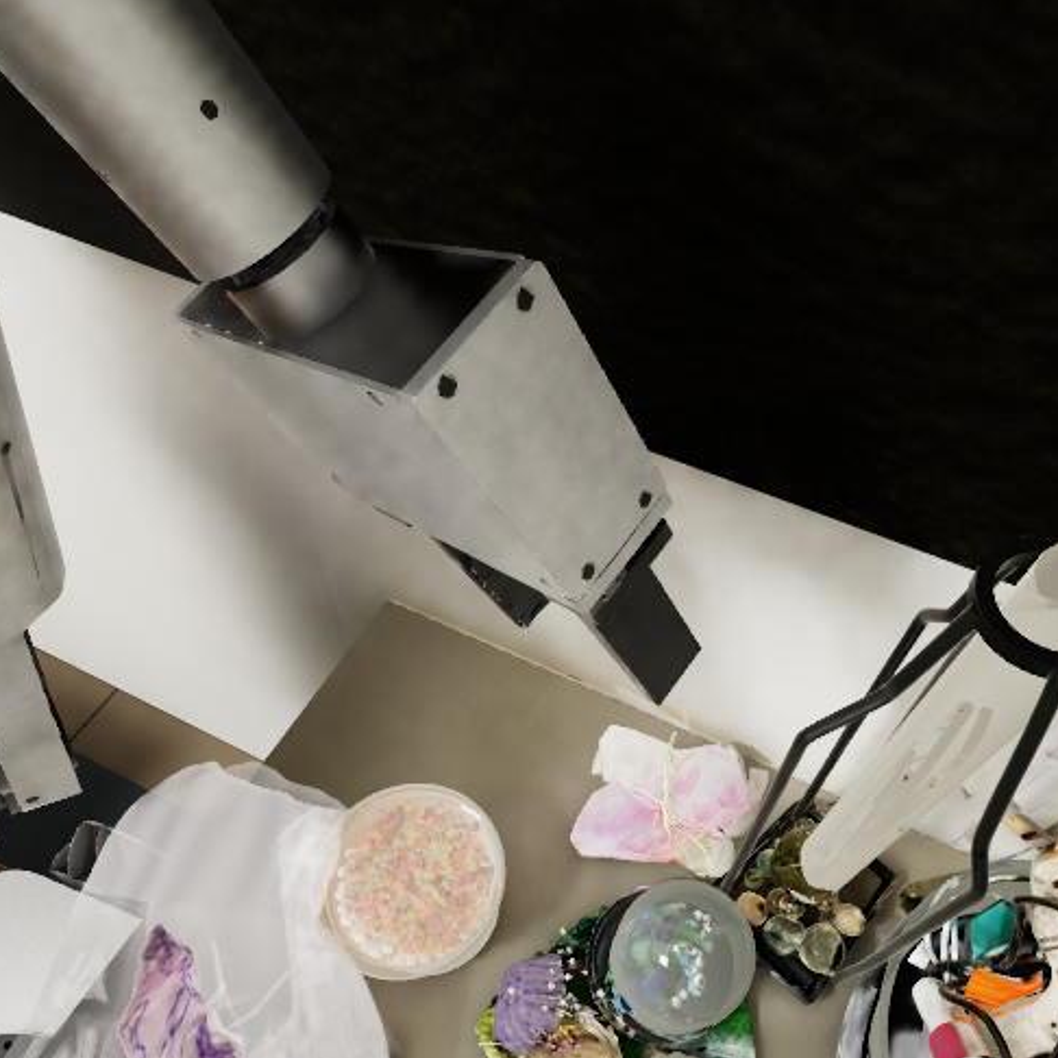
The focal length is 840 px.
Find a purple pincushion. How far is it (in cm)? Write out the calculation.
Pixel: (532, 1011)
Opposite edges: (498, 991), (563, 1014)
Span in the image = √((563 - 498)² + (1014 - 991)²) = 69 px
Actual span ≈ 3.9 cm
Depth = focal length × actual span / span in the image = 840 × 3.9 / 69 = 47.5 cm
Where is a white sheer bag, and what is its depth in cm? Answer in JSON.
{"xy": [190, 1000], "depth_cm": 44.8}
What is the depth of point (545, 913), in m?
0.539
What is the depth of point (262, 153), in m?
0.182
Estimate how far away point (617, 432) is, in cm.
21.7
